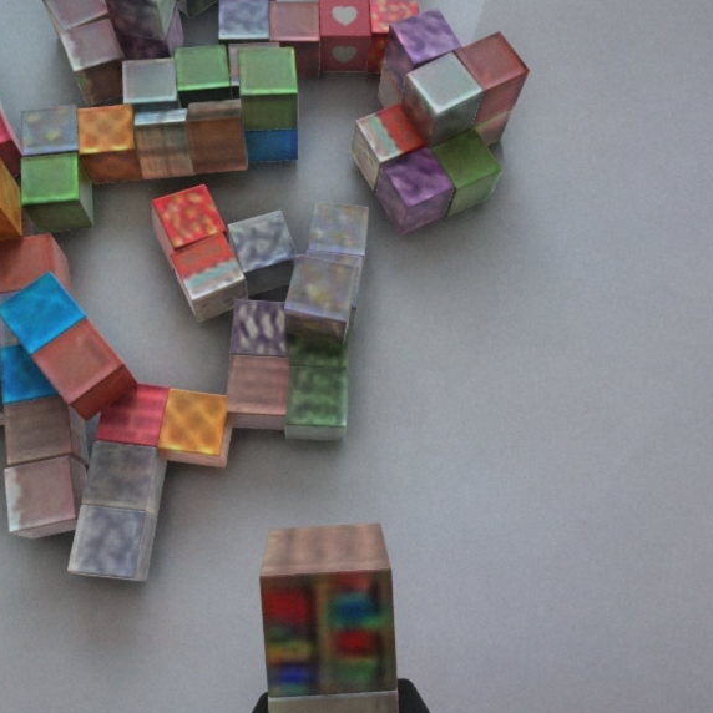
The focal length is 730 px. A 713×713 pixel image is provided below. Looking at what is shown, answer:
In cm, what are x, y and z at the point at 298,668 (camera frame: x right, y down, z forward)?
(-0.9, 4.8, 11.1)

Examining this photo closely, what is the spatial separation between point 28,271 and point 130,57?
0.104m

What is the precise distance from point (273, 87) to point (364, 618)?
196mm

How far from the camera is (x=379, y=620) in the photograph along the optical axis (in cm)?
11.1

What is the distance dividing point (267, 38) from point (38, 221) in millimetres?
113

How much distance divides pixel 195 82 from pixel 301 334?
110 mm

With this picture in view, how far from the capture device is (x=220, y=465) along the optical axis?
0.244 m

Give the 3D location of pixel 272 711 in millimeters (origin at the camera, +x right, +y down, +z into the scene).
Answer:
(-13, 55, 112)

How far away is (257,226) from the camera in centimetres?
25.7

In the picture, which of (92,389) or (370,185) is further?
(370,185)

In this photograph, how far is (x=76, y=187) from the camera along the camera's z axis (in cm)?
25.6

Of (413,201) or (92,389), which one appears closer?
(92,389)

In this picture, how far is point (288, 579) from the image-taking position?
4.32 inches

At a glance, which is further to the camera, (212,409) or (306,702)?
(212,409)

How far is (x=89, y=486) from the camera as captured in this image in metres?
0.223

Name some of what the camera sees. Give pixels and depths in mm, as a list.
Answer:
- purple cube [418, 191]: 266 mm
- mottled block [325, 320]: 227 mm
- pale pink block [44, 506]: 220 mm

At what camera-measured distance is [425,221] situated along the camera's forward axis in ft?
0.925

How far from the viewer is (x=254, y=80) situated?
25.2 cm
